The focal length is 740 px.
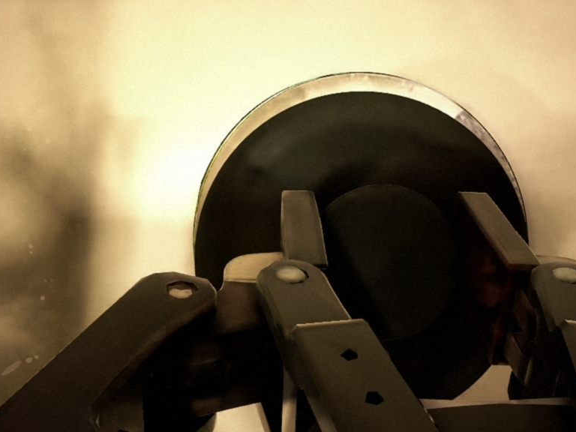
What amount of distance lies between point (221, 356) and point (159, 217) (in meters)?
0.135

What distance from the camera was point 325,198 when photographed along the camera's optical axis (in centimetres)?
18.8

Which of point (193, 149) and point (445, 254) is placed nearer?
point (445, 254)

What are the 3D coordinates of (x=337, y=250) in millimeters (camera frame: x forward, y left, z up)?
(164, -11, -8)

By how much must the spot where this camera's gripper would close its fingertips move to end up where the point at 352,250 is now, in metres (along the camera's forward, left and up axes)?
(-0.008, 0.007, -0.004)

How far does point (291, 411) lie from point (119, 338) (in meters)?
0.026

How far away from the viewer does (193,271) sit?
0.249 metres

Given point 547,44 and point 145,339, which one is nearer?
point 145,339

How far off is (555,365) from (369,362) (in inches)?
1.20

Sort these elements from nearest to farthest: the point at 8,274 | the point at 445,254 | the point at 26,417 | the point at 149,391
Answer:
1. the point at 26,417
2. the point at 149,391
3. the point at 445,254
4. the point at 8,274

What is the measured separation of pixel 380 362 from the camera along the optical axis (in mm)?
95

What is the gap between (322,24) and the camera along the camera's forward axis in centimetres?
25.4

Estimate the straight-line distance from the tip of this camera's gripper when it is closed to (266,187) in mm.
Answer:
32

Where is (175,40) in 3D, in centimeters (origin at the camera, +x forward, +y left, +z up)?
(25.0, 3.8, 5.9)

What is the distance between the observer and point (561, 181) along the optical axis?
0.257 m

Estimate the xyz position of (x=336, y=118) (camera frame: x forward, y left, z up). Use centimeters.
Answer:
(18.9, -1.2, 2.5)

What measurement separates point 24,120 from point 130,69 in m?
0.039

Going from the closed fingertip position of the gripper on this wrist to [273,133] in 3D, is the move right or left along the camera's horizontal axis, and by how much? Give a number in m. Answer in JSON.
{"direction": "left", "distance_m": 0.025}

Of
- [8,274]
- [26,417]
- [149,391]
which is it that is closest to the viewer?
[26,417]

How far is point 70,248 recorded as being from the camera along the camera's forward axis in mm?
244

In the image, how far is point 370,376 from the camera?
93 mm

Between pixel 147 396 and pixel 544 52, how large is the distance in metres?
0.192

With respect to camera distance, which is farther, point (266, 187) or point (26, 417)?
point (266, 187)

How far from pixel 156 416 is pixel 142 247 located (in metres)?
0.128

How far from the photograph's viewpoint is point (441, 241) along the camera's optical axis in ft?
0.545

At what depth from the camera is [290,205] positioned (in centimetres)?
15.7

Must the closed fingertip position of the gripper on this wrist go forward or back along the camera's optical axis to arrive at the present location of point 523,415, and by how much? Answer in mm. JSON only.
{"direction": "back", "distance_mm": 74}
